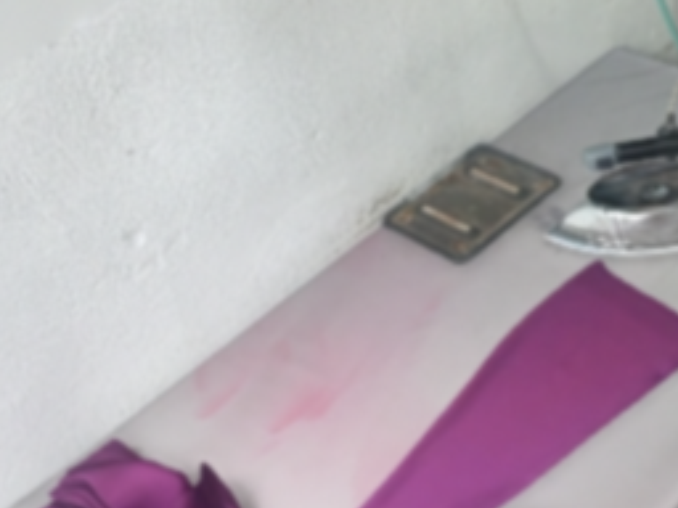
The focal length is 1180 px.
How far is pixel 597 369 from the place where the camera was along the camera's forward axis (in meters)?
1.36

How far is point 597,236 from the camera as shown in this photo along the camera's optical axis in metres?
1.52

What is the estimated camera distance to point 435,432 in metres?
1.34

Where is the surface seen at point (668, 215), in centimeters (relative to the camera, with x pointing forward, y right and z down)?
(147.0, 41.4, -4.8)

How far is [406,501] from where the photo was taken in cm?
127.6

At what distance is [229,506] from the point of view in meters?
1.28

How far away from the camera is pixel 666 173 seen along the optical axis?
1502mm

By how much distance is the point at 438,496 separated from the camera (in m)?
1.27

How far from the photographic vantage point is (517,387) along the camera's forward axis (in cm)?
136.6

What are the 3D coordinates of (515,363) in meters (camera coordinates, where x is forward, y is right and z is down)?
(1.395, 0.210, 0.131)
